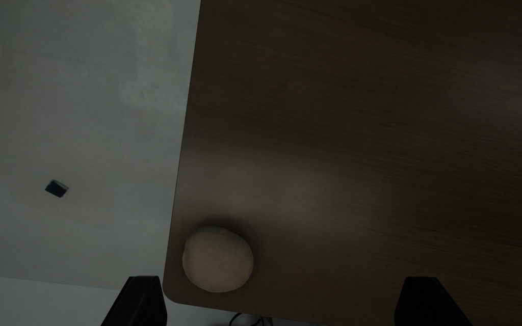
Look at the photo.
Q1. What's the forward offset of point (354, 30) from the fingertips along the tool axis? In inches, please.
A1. About 5.6 inches along the axis.

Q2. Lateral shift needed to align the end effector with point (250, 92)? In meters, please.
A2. Estimate: 0.014 meters left.

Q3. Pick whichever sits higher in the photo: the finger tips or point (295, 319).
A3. The finger tips are higher in the photo.

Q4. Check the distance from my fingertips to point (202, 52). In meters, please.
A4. It measures 0.160 meters.

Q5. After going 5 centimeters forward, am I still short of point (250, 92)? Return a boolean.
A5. True

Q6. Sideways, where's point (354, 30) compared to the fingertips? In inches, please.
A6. Best guess: 2.4 inches right.

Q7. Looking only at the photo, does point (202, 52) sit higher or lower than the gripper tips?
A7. Point (202, 52) is higher in the photo.

